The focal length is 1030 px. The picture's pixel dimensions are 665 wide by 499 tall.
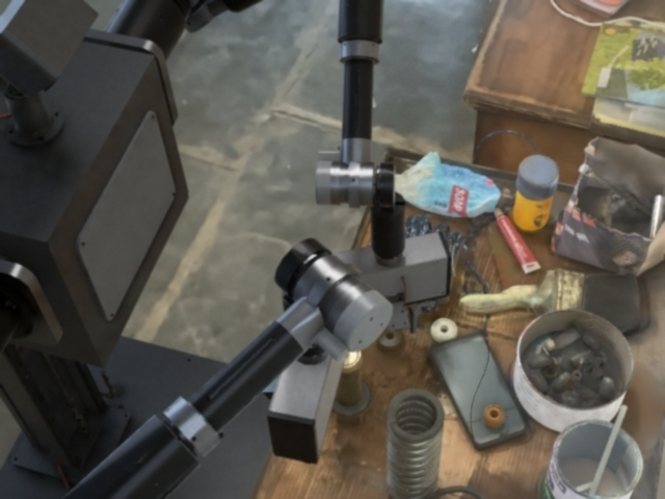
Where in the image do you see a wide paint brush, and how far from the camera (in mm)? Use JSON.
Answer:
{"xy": [615, 299], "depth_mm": 1450}

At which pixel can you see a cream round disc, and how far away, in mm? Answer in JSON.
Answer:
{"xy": [453, 327], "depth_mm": 1442}

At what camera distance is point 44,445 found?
201.7 cm

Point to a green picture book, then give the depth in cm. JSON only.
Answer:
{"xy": [622, 79], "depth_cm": 202.1}

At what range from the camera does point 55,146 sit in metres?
1.197

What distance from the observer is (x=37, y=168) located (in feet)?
3.863

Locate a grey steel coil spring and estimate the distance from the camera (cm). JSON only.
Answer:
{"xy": [408, 416], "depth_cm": 122.9}

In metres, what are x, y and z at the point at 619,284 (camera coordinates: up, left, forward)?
(-0.049, -0.408, 1.465)

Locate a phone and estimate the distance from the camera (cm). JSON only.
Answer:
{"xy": [480, 378], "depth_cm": 139.0}

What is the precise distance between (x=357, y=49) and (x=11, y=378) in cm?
87.6

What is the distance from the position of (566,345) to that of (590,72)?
83.0 cm

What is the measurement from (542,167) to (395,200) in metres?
0.340

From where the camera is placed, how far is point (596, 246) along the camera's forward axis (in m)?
1.450

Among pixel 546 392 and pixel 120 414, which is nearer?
pixel 546 392

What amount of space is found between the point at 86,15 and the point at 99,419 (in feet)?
3.700

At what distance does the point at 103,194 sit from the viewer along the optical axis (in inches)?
48.04

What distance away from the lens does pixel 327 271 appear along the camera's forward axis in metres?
0.821

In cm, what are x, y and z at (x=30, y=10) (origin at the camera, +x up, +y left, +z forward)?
(23.9, 30.3, 103.4)

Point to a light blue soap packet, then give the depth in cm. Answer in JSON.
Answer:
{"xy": [476, 189], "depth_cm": 154.3}

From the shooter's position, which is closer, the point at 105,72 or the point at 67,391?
the point at 105,72

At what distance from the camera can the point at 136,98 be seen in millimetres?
1255

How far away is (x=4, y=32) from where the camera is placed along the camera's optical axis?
101.2 cm

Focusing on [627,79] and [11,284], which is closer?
[11,284]
